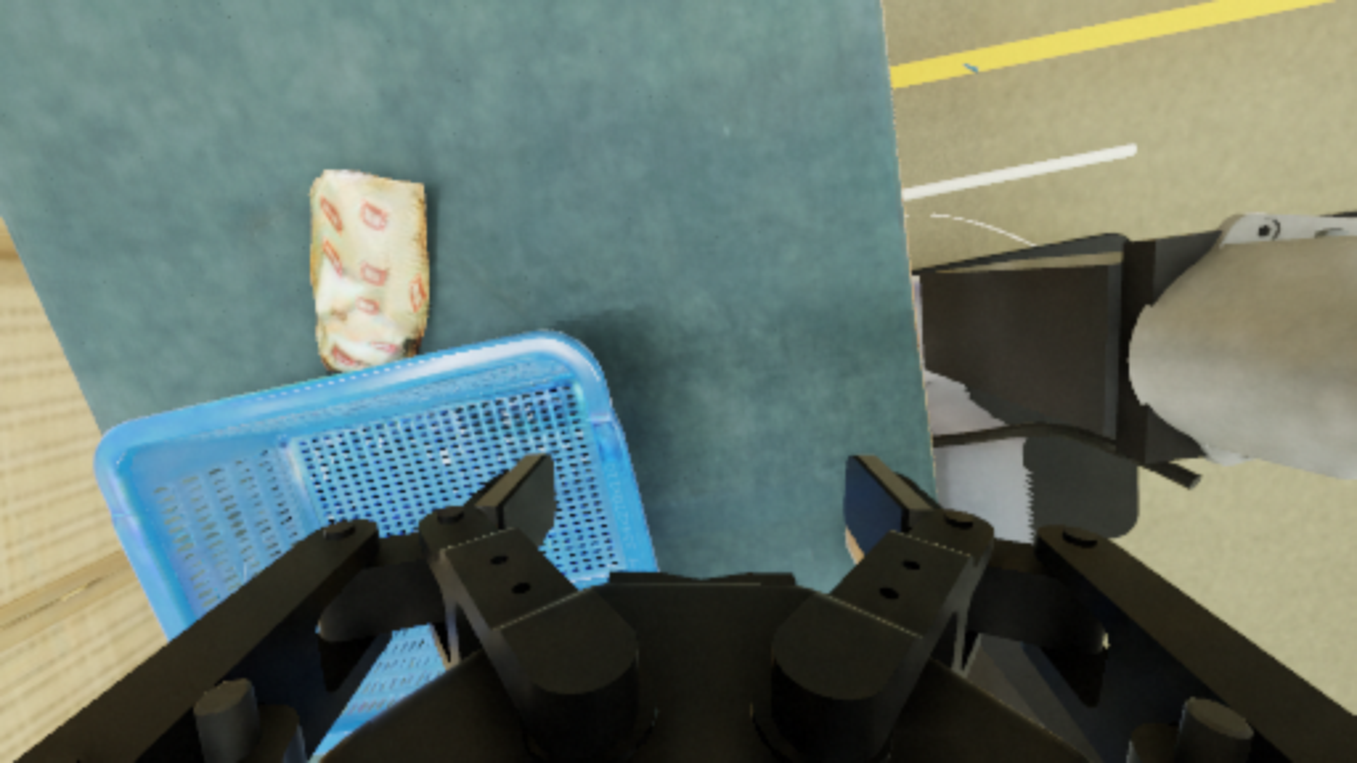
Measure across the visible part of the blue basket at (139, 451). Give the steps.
Real span ≈ 35.3 cm
Opposite edges: (127, 554), (625, 444)
Span in pixels = √((625 − 127)² + (554 − 444)²) = 510 px
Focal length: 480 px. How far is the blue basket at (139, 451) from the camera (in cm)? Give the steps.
Depth = focal length × real span ÷ span in pixels = 480 × 35.3 ÷ 510 = 33.2 cm
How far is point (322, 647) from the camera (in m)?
0.089
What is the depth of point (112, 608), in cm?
79.3
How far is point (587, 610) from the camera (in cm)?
5.8
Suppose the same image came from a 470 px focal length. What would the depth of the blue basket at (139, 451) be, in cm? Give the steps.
Depth = focal length × real span ÷ span in pixels = 470 × 35.3 ÷ 510 = 32.5 cm
